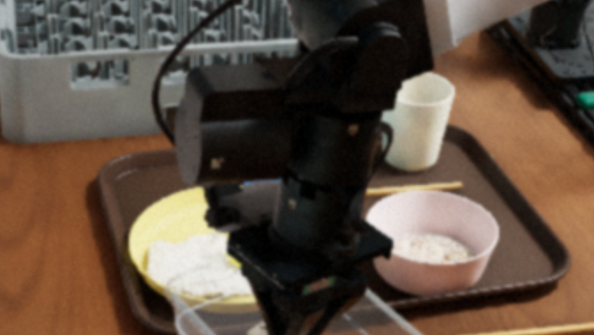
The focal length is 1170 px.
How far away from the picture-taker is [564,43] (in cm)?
140.4

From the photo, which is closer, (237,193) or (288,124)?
(288,124)

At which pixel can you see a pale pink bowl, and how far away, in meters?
(399, 272), 1.027 meters

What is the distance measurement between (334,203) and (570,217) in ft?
1.611

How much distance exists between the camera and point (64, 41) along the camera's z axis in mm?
1417

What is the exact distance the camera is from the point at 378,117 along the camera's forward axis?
73.7 cm

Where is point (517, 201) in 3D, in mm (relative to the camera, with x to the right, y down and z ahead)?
(220, 34, 1170)

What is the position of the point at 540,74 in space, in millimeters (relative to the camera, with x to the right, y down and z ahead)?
(290, -110, 1404)

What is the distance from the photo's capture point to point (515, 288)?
1.042 meters

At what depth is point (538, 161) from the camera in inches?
49.87

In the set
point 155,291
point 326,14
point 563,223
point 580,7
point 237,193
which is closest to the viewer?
point 326,14

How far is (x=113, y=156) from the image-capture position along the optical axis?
1236mm

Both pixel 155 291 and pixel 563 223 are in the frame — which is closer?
pixel 155 291

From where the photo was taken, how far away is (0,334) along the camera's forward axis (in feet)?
3.220

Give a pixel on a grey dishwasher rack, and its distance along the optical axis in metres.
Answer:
(36,99), 1.224 metres

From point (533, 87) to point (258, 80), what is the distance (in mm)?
769

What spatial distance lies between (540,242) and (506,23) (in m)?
0.436

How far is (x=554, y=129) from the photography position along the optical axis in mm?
1328

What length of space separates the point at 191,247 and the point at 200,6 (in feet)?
1.779
